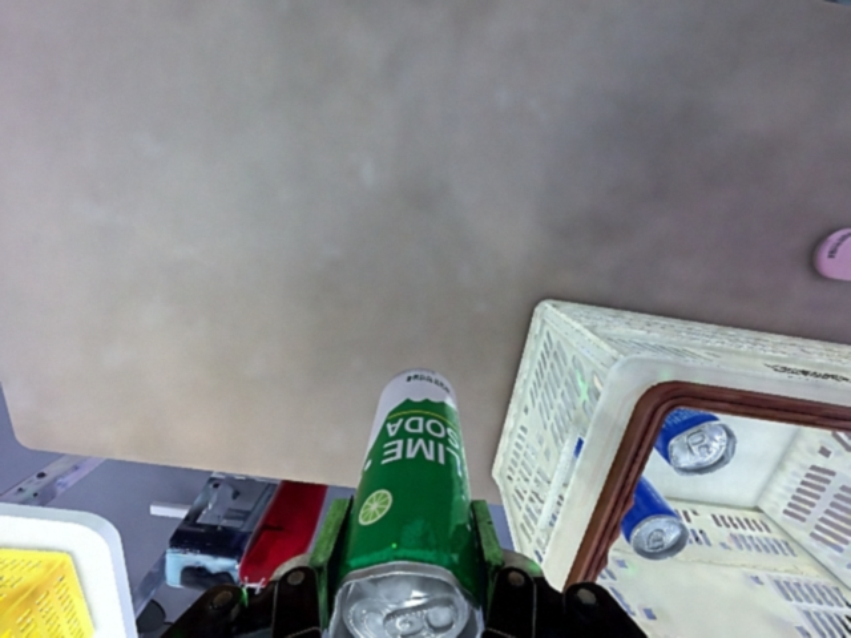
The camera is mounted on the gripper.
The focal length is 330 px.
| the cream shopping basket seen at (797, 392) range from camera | 19.8 cm |
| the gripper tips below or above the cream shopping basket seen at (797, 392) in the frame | below |
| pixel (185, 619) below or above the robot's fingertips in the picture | below |
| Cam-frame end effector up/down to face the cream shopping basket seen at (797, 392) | up |
